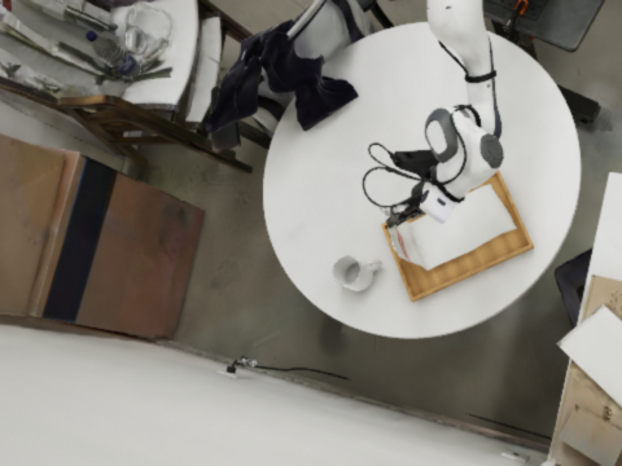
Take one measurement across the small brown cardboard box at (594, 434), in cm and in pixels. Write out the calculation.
Physical span ≈ 8.6 cm
Endpoints: (583, 454), (603, 420)
Apparent span = √((603 − 583)² + (454 − 420)²) = 39 px
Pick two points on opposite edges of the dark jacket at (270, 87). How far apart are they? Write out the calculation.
Physical span ≈ 36.6 cm
Endpoints: (207, 129), (321, 55)
Apparent span = √((321 − 207)² + (129 − 55)²) = 136 px
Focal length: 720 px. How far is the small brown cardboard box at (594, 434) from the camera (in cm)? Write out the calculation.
Distance = focal length × physical span / apparent span = 720 × 8.6 / 39 = 158.8 cm
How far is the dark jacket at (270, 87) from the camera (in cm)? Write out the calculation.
Distance = focal length × physical span / apparent span = 720 × 36.6 / 136 = 193.8 cm
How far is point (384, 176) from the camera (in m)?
2.02
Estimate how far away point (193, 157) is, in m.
3.10
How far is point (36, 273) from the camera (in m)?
2.26
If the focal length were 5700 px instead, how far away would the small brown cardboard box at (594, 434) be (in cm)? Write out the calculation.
Distance = focal length × physical span / apparent span = 5700 × 8.6 / 39 = 1256.9 cm
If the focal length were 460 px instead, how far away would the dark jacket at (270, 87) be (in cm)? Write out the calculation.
Distance = focal length × physical span / apparent span = 460 × 36.6 / 136 = 123.8 cm
